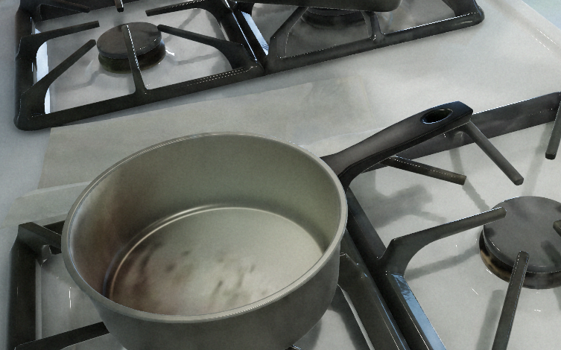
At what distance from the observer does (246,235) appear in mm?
468

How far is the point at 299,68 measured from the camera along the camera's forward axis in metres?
0.69

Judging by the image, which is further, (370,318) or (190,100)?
(190,100)

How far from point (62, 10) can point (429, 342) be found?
61.6 cm

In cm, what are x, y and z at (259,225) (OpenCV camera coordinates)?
(-1.4, 3.3, 47.5)

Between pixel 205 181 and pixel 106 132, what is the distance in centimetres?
18.1

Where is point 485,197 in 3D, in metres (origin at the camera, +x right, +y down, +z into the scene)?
(0.158, 0.018, 0.558)

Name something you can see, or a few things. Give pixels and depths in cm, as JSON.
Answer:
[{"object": "small saucepan", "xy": [212, 235], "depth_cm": 47.2}, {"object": "stove grate", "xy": [369, 310], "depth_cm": 43.7}]

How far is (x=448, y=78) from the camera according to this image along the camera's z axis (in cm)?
64.4

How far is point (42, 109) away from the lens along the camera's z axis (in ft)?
2.17

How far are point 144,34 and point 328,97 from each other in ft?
0.78

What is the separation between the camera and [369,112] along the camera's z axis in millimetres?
611

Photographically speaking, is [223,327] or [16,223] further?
[16,223]

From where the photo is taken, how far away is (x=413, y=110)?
2.004 ft

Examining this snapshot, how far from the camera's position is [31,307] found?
18.64 inches

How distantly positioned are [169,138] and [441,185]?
0.746 ft

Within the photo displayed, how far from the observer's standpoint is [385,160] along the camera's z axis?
1.700 ft

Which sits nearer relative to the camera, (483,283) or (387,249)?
(387,249)
